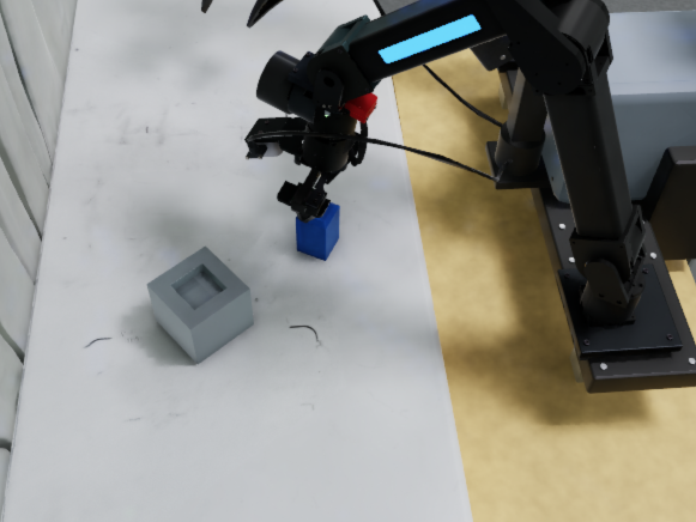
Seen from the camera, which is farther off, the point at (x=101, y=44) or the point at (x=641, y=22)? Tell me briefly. The farther one is the point at (x=101, y=44).
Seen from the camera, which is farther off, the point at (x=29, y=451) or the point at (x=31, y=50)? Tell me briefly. The farther one is the point at (x=31, y=50).
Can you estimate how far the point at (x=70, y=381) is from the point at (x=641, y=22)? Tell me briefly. Around 32.9 inches.
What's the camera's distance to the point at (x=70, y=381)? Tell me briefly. 44.1 inches or so.
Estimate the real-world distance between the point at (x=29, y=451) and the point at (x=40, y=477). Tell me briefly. I get 1.4 inches.
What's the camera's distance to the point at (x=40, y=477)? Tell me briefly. Depth: 41.0 inches.
